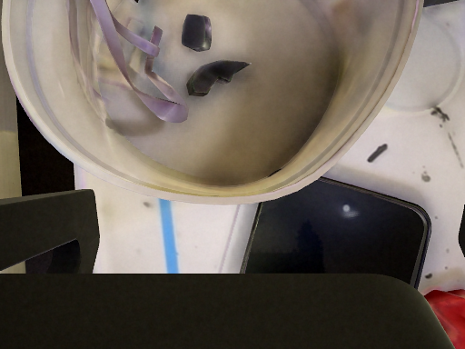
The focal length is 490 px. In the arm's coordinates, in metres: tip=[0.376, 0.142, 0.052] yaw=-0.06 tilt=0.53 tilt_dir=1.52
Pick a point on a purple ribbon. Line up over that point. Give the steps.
Purple ribbon: pixel (174, 114)
Where the gripper would land: (256, 227)
Gap right in the image ≈ -0.039 m
Gap up in the image ≈ 0.052 m
Image right, in the arm's axes = (cos(yaw), sin(yaw)) = (cos(-0.06), sin(-0.06)) = (0.998, -0.060)
Image up, in the arm's axes = (-sin(yaw), cos(yaw)) = (0.060, 0.998)
Move = gap right · image right + gap up · image up = -0.039 · (0.998, -0.060) + 0.052 · (0.060, 0.998) = (-0.036, 0.054) m
New position = tip + move = (0.376, 0.142) + (-0.036, 0.054) = (0.340, 0.196) m
Length of the move = √((-0.036)² + 0.054²) = 0.065 m
Already lined up (within 0.02 m)? 0.065 ≥ 0.02, so no
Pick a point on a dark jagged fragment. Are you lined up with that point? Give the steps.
Dark jagged fragment: pixel (195, 83)
Where the gripper would land: (256, 227)
Gap right in the image ≈ -0.030 m
Gap up in the image ≈ 0.073 m
Image right, in the arm's axes = (cos(yaw), sin(yaw)) = (cos(-0.06), sin(-0.06)) = (0.998, -0.060)
Image up, in the arm's axes = (-sin(yaw), cos(yaw)) = (0.060, 0.998)
Move = gap right · image right + gap up · image up = -0.030 · (0.998, -0.060) + 0.073 · (0.060, 0.998) = (-0.026, 0.075) m
New position = tip + move = (0.376, 0.142) + (-0.026, 0.075) = (0.350, 0.217) m
Length of the move = √((-0.026)² + 0.075²) = 0.079 m
Lined up (within 0.02 m)? 0.079 ≥ 0.02, so no
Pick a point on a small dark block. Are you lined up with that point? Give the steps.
Small dark block: pixel (197, 33)
Where the gripper would land: (256, 227)
Gap right in the image ≈ -0.030 m
Gap up in the image ≈ 0.101 m
Image right, in the arm's axes = (cos(yaw), sin(yaw)) = (cos(-0.06), sin(-0.06)) = (0.998, -0.060)
Image up, in the arm's axes = (-sin(yaw), cos(yaw)) = (0.060, 0.998)
Move = gap right · image right + gap up · image up = -0.030 · (0.998, -0.060) + 0.101 · (0.060, 0.998) = (-0.024, 0.103) m
New position = tip + move = (0.376, 0.142) + (-0.024, 0.103) = (0.352, 0.245) m
Length of the move = √((-0.024)² + 0.103²) = 0.106 m
Lined up (within 0.02 m)? 0.106 ≥ 0.02, so no
